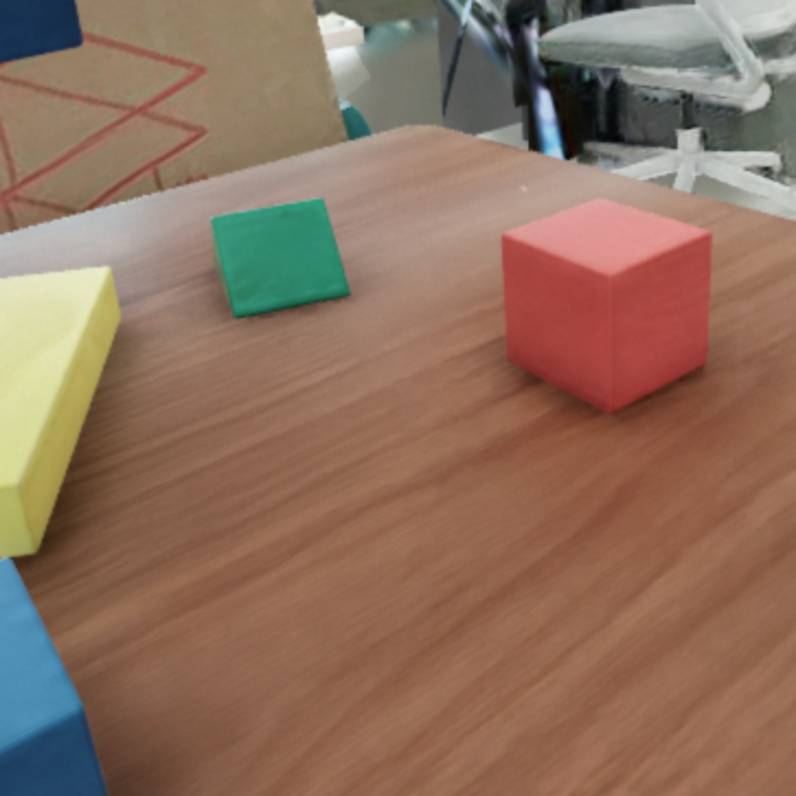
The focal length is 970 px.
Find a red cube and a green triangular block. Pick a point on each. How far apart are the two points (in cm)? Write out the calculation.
Red cube: at (615, 303), depth ≈ 17.6 cm
Green triangular block: at (281, 257), depth ≈ 24.3 cm
Difference in the image plane ≈ 7.1 cm
Depth difference = 24.3 − 17.6 = 6.7 cm
Total distance = √(difference in the image plane² + depth difference²) = √(7.1² + 6.7²) = 9.8 cm
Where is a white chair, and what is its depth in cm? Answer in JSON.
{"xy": [720, 18], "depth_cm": 190.1}
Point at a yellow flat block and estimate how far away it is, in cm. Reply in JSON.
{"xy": [12, 345], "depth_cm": 19.8}
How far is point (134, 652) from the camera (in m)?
0.138
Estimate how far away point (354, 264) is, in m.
0.263
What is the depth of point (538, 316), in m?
0.193
